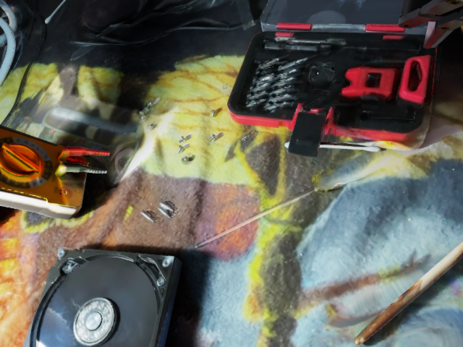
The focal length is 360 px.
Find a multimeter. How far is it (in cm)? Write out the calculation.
Location: (37, 165)
Edges: (37, 213), (54, 143)
Apparent span = √((54 − 37)² + (213 − 143)²) = 72 px
Real span ≈ 6.3 cm
Depth = focal length × real span ÷ apparent span = 360 × 6.3 ÷ 72 = 31.5 cm
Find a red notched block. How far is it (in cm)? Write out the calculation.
Location: (375, 81)
Edges: (347, 84), (392, 86)
Apparent span = √((392 − 347)² + (86 − 84)²) = 45 px
Real span ≈ 3.5 cm
Depth = focal length × real span ÷ apparent span = 360 × 3.5 ÷ 45 = 28.0 cm
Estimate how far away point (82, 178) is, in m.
0.327
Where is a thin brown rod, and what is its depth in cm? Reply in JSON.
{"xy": [457, 254], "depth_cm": 23.4}
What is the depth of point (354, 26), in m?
0.326
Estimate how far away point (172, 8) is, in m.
0.423
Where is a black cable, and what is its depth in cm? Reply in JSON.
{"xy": [42, 37], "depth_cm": 47.8}
